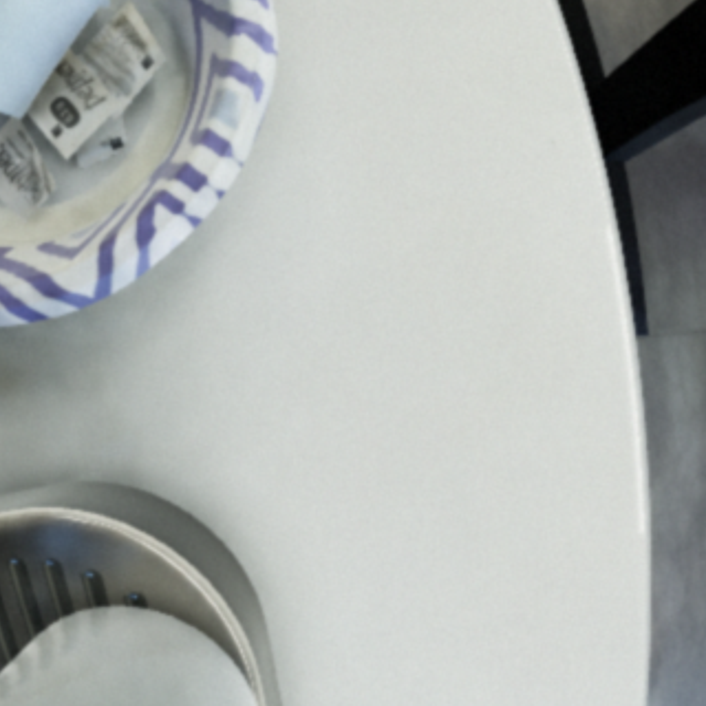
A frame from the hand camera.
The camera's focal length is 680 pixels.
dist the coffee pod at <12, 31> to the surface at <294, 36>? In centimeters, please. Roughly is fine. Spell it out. Nine centimetres
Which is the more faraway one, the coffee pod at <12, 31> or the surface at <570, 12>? The surface at <570, 12>
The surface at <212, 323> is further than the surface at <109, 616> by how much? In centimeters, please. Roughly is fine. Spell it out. Five centimetres
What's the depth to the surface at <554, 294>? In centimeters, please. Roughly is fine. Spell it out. Twenty-one centimetres
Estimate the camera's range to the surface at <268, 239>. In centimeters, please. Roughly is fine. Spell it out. Twenty-one centimetres
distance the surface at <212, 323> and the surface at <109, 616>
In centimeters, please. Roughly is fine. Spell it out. Nine centimetres
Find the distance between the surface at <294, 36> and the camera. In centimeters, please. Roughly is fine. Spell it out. Twenty-one centimetres
